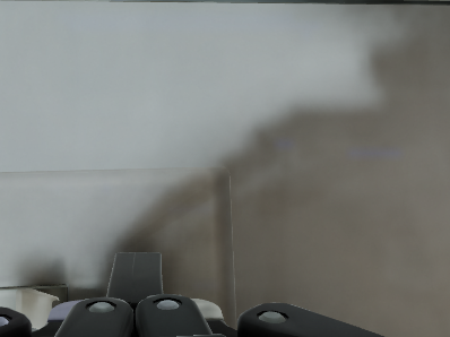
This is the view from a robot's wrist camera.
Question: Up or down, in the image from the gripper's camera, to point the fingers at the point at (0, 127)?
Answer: Up, in the image.

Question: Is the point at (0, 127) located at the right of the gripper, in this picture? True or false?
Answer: false

